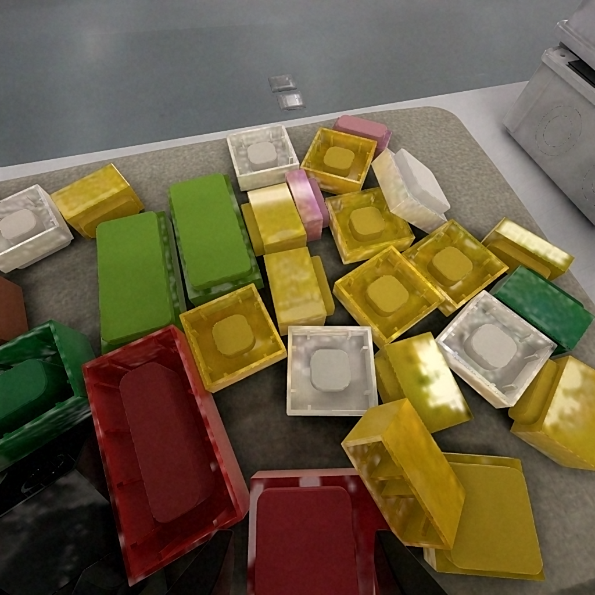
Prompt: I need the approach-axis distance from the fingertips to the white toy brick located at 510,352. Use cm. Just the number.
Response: 3.8

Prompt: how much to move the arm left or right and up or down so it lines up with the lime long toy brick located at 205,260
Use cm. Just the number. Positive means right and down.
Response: (-4.1, -7.7)

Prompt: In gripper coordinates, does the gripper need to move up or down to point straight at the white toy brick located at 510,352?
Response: up

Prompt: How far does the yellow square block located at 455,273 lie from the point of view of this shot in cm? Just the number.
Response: 12.7

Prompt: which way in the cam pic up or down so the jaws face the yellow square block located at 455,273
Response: up

